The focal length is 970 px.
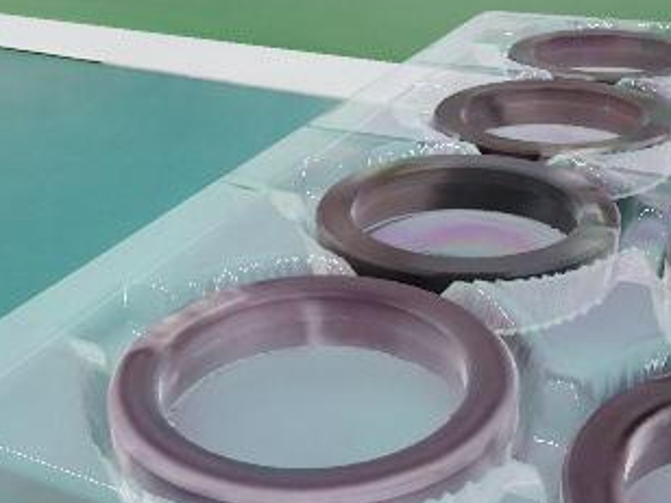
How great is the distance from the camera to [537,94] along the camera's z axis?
0.827 ft

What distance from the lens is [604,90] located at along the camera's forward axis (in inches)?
9.66

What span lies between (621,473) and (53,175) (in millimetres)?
175

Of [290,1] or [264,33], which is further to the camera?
[290,1]

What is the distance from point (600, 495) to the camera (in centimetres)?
11.0

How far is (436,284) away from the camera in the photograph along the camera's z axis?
0.161 meters

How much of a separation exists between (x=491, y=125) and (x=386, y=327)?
4.44 inches

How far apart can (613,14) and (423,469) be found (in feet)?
1.008

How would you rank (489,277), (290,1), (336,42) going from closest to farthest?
(489,277) → (336,42) → (290,1)

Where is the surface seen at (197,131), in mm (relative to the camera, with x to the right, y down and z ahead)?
(-39, -34, 273)

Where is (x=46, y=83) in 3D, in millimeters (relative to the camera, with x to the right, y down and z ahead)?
(-97, -57, 323)

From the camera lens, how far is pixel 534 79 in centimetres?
25.6

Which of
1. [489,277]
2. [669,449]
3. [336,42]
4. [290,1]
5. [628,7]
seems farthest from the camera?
[290,1]

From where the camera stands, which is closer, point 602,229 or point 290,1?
point 602,229

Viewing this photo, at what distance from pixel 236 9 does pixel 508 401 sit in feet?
1.054

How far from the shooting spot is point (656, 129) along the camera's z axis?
8.58 inches

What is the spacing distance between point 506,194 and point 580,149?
0.065 feet

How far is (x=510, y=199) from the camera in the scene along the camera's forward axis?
0.204m

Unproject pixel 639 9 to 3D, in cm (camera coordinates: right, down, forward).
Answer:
(12.1, -9.6, 38.6)

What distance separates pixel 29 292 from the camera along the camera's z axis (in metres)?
0.189

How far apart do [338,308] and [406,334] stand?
0.011m

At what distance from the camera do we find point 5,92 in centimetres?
31.5

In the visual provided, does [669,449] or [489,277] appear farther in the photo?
[489,277]
